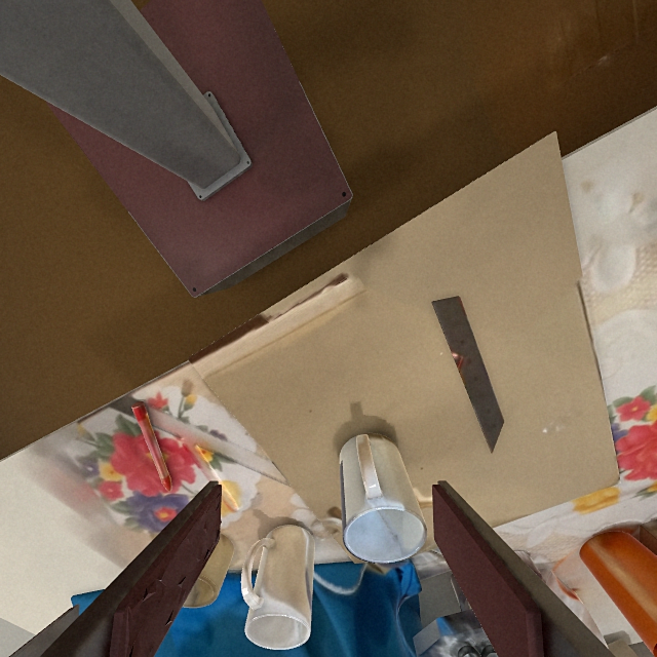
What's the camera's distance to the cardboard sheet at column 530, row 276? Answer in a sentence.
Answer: The estimated depth of the cardboard sheet at column 530, row 276 from the camera is 0.23 metres.
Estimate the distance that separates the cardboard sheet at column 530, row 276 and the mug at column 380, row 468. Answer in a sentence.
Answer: The Euclidean distance from the cardboard sheet at column 530, row 276 to the mug at column 380, row 468 measures 0.26 metres.
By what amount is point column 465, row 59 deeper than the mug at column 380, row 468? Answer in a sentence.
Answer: Along the optical axis, point column 465, row 59 is offset behind the mug at column 380, row 468 by 0.52 metres.
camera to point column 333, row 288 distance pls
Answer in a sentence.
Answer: The distance from the camera to point column 333, row 288 is 0.23 metres.
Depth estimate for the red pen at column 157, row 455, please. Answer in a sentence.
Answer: The camera is separated from the red pen at column 157, row 455 by 0.29 metres.
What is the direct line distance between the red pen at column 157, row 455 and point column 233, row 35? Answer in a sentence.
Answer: Taking depth into account, the red pen at column 157, row 455 and point column 233, row 35 are 0.89 metres apart.
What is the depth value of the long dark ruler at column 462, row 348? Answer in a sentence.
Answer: The range from the camera to the long dark ruler at column 462, row 348 is 0.25 metres.
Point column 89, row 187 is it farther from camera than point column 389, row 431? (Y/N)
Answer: Y
